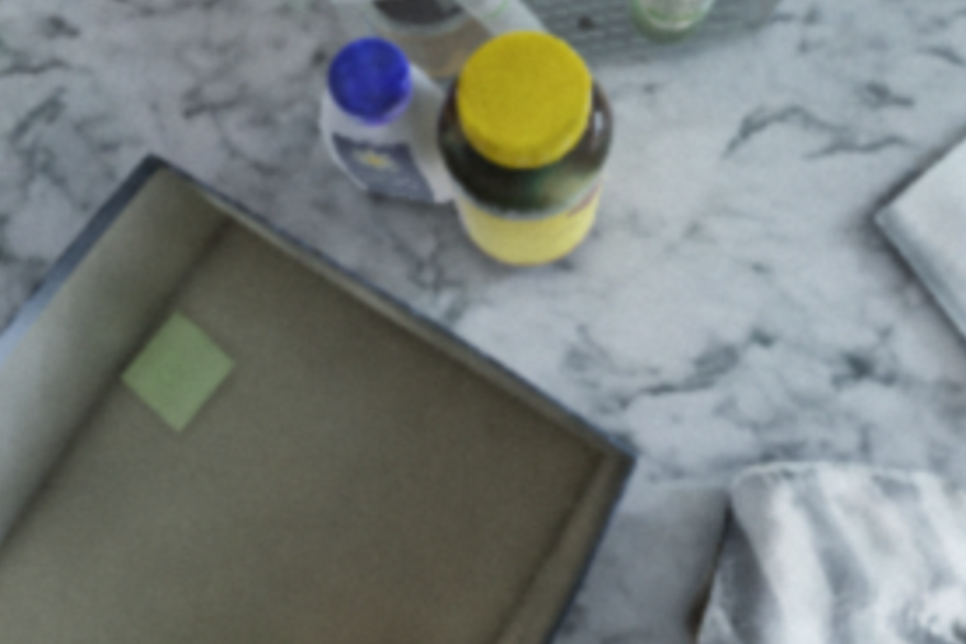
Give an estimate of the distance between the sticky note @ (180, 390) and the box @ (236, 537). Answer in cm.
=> Approximately 9 cm.
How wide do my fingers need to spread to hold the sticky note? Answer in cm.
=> The sticky note: about 5 cm.
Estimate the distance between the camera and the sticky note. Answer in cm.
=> About 47 cm from the camera.
